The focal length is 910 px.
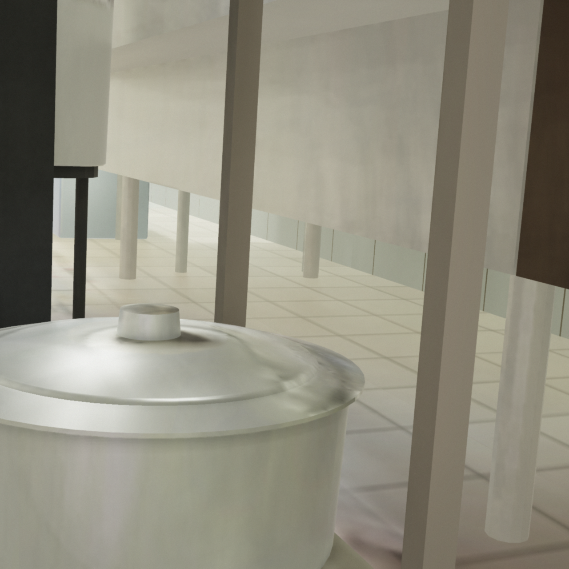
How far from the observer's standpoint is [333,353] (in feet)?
2.47

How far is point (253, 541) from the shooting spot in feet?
1.92

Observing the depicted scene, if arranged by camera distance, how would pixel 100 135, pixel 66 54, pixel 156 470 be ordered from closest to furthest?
pixel 156 470, pixel 66 54, pixel 100 135

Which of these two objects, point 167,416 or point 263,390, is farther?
point 263,390

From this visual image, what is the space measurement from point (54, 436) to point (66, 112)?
98.7cm

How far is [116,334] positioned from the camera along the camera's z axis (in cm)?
67.9

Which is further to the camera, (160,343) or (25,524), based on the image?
(160,343)

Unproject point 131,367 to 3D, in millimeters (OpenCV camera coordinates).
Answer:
(-102, 55, 606)

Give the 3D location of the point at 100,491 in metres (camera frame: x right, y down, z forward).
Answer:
(-0.111, 0.125, 0.546)

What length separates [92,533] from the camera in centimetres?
55.2

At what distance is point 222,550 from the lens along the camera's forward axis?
572mm

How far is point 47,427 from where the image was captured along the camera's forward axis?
53.2 cm

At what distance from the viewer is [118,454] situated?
54.2 centimetres

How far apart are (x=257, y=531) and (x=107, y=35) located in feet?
3.65

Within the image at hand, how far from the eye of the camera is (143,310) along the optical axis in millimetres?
672

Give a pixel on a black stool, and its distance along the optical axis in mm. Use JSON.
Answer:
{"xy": [81, 254], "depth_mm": 1608}

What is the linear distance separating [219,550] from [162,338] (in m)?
0.17

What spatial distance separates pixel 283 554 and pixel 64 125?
100.1cm
